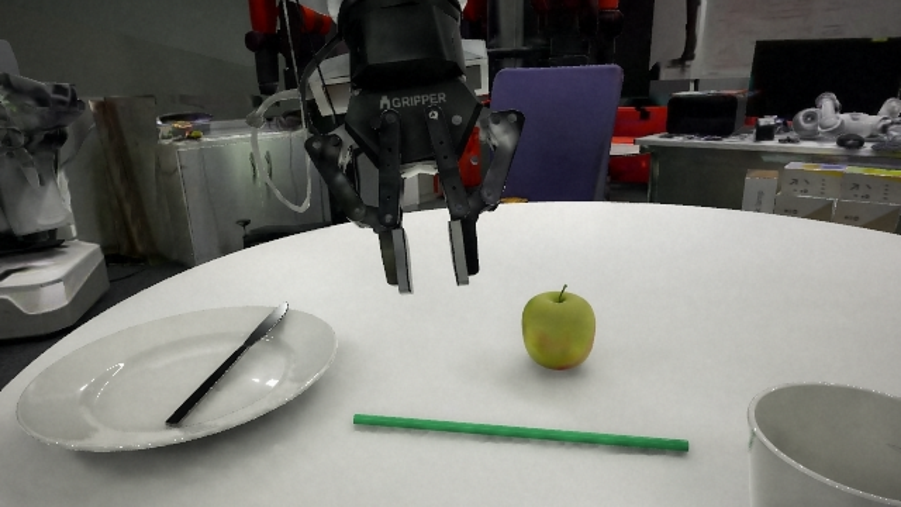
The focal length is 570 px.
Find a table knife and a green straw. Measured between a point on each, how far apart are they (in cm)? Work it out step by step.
Table knife: pixel (186, 406), depth: about 45.6 cm
Green straw: pixel (465, 428), depth: about 43.0 cm
Difference in the image plane: about 22.5 cm
Depth difference = 45.6 - 43.0 = 2.6 cm
Straight-line distance = sqrt(difference in the image plane^2 + depth difference^2) = sqrt(22.5^2 + 2.6^2) = 22.6 cm
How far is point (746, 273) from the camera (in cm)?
74.8
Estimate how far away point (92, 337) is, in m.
0.638
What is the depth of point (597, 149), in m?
1.872
